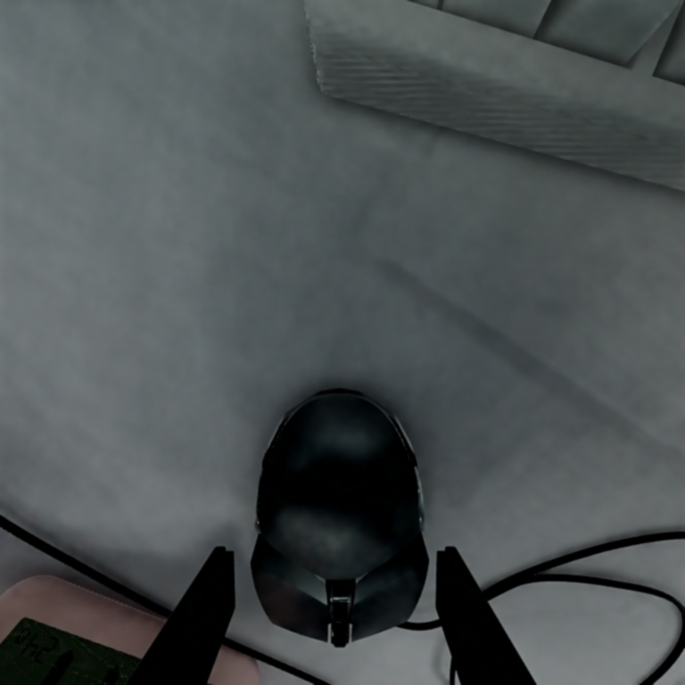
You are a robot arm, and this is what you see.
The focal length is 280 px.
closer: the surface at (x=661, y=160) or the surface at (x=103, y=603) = the surface at (x=661, y=160)
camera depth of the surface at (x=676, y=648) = 161 mm
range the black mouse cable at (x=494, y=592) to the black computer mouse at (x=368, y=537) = 106 mm
